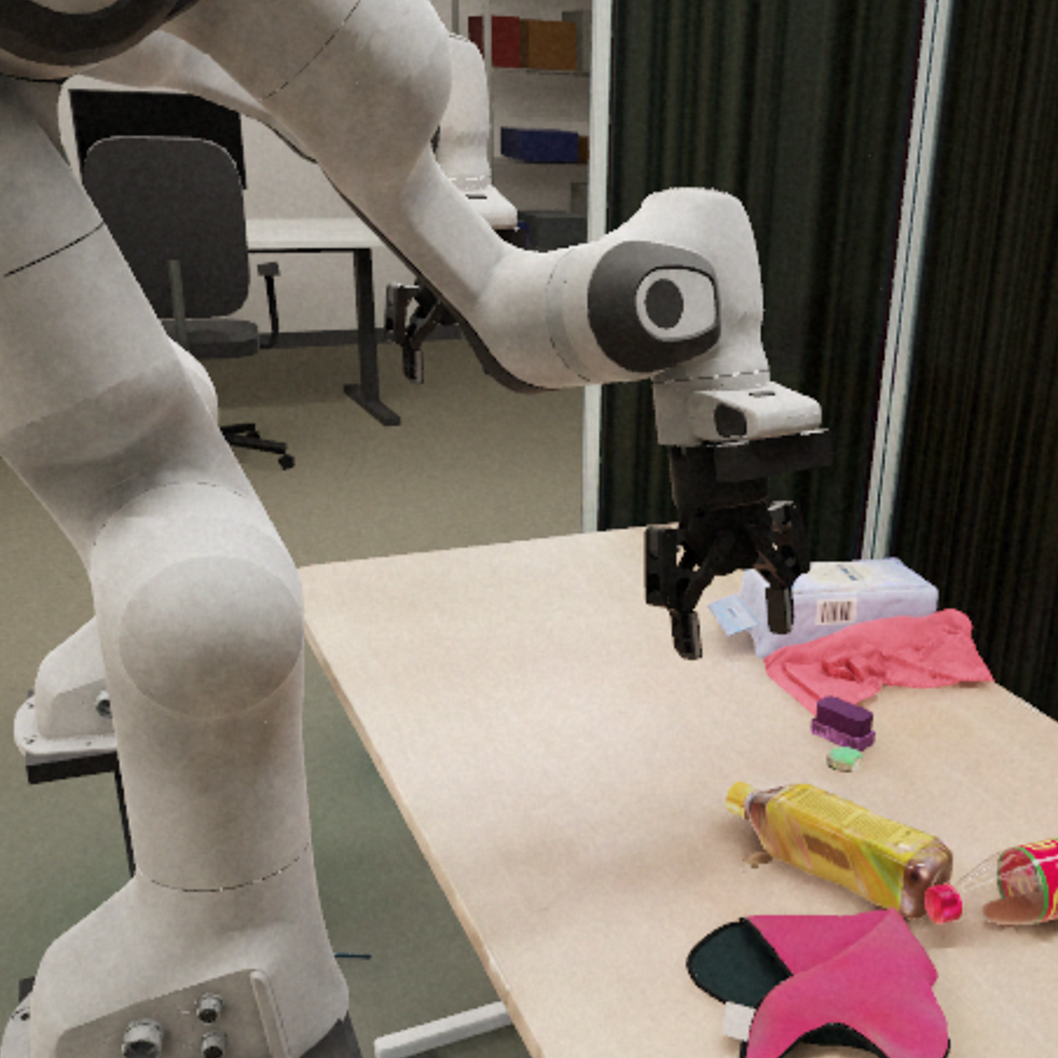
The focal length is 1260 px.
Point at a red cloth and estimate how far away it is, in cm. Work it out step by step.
Location: (862, 670)
Edge pixels: (774, 681), (973, 642)
Span in the image = √((973 - 774)² + (681 - 642)²) = 203 px
Actual span ≈ 24.3 cm
Distance from the camera = focal length · actual span / span in the image = 1260 · 24.3 / 203 = 150.8 cm
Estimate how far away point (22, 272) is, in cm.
61.3
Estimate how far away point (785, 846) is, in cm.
109.9
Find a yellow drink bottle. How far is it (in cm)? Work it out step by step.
Location: (904, 857)
Edge pixels: (830, 880), (861, 807)
Span in the image = √((861 - 830)² + (880 - 807)²) = 79 px
Actual span ≈ 6.7 cm
Distance from the camera = focal length · actual span / span in the image = 1260 · 6.7 / 79 = 106.9 cm
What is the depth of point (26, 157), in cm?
61.2
